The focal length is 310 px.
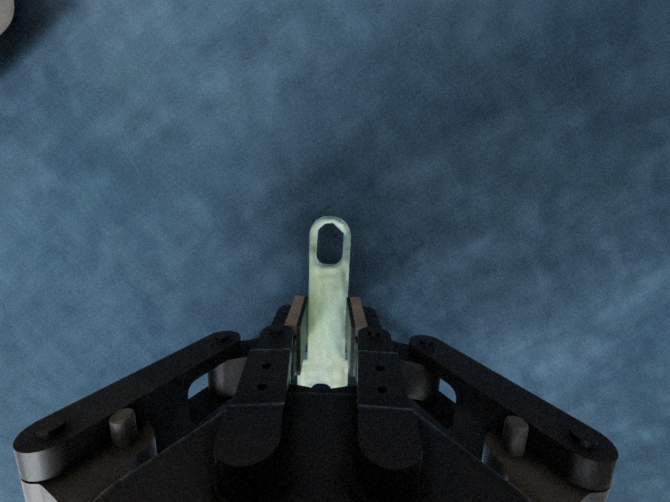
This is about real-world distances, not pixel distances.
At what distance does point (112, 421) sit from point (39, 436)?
0.50 inches

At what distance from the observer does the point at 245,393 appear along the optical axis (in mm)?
73

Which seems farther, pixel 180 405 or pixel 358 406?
pixel 180 405

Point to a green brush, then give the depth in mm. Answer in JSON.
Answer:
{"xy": [332, 296], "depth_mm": 155}

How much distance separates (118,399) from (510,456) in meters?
0.097

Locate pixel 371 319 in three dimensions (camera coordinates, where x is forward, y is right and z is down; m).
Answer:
(0.140, 0.016, 0.031)

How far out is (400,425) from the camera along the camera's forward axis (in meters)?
0.062

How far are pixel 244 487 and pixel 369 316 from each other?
0.095 m

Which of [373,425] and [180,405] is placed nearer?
[373,425]

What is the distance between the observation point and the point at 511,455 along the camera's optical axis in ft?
0.240

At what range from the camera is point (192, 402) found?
0.343 feet

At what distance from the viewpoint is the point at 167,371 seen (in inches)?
3.51

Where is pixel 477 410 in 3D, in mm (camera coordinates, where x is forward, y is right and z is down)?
(86, 40, 44)

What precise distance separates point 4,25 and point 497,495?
260 mm

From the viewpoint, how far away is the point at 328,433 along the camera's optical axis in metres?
0.070

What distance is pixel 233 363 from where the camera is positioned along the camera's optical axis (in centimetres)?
10.6

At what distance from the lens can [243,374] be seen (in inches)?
3.17
